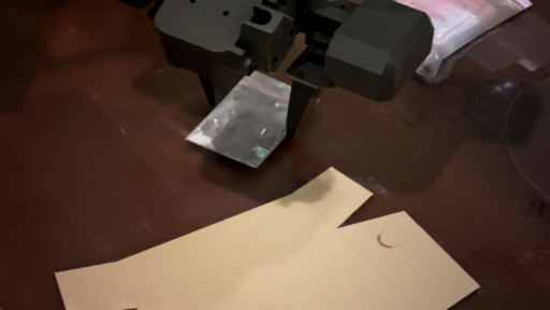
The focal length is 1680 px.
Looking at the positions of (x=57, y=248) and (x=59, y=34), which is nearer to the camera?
(x=57, y=248)

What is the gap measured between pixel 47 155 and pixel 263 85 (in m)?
0.14

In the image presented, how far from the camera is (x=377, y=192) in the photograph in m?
0.96

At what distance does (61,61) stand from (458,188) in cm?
26.1

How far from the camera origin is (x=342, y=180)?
961mm

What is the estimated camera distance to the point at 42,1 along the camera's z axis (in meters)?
1.09

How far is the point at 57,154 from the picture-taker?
97.2cm

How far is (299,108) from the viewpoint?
0.96 m

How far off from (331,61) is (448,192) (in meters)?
0.12

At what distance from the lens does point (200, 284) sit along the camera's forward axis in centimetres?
89.2

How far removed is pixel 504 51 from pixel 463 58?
0.03m

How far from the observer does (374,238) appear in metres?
0.93

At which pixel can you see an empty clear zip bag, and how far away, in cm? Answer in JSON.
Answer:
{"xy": [245, 141], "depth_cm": 97.7}

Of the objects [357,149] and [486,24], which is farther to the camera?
[486,24]

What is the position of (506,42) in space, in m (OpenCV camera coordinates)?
(0.148, -0.072, 1.073)

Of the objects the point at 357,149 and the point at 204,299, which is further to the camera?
the point at 357,149

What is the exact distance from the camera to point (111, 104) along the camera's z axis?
1009 millimetres

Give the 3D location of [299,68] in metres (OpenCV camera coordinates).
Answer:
(0.013, -0.048, 0.923)
